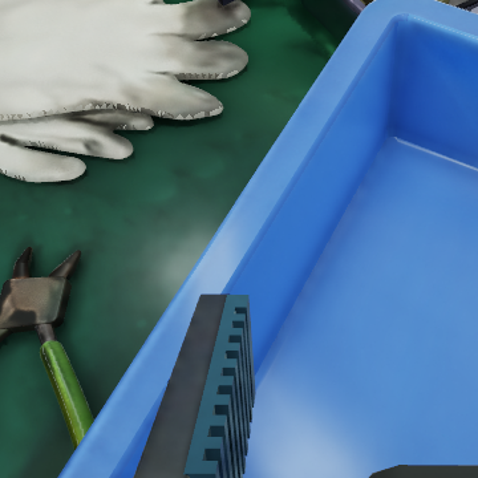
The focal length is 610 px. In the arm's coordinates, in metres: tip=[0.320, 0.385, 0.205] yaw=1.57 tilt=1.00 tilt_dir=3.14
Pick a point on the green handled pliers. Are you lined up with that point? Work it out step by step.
Green handled pliers: at (43, 310)
Spot straight below the gripper: (353, 460)
Error right in the picture ≈ -0.136 m
Error up in the picture ≈ 0.063 m
Picture right, in the arm's axes = (cos(yaw), sin(yaw)) = (cos(1.57), sin(1.57)) = (0.001, 1.000)
Picture up, in the arm's axes = (-sin(yaw), cos(yaw)) = (-1.000, 0.001)
Move = error right * picture right + error up * picture up = -0.136 * (0.001, 1.000) + 0.063 * (-1.000, 0.001) = (-0.063, -0.136) m
Goal = tip + move = (0.320, 0.385) + (-0.063, -0.136) = (0.257, 0.249) m
Distance to move = sqrt((-0.063)^2 + (-0.136)^2) = 0.150 m
Lined up (within 0.02 m)? 0.150 >= 0.02, so no
